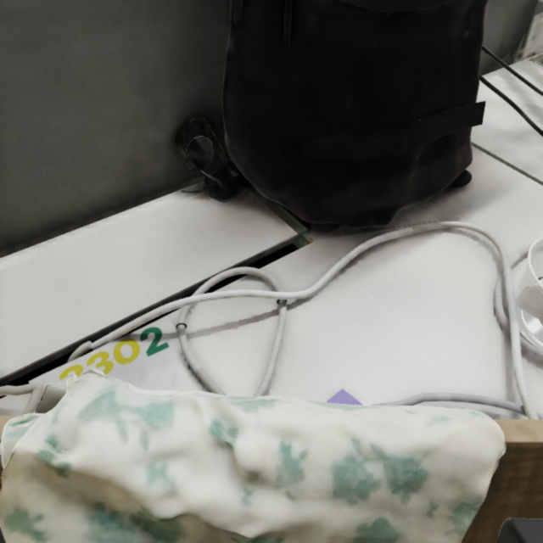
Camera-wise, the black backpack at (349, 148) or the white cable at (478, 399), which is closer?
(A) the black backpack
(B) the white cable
(B) the white cable

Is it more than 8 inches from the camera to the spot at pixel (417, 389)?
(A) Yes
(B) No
(A) Yes

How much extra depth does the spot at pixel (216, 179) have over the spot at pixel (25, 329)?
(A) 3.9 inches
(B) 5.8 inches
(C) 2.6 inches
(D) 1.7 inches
(B) 5.8 inches

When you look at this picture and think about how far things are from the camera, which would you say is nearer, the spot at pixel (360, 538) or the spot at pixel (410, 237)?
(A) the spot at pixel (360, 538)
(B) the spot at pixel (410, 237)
(A) the spot at pixel (360, 538)

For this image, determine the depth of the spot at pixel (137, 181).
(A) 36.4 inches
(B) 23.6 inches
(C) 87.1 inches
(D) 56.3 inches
(B) 23.6 inches

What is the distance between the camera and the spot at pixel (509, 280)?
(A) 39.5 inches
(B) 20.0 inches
(B) 20.0 inches

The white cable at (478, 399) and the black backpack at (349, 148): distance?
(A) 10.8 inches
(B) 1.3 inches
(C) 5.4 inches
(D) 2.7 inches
(A) 10.8 inches

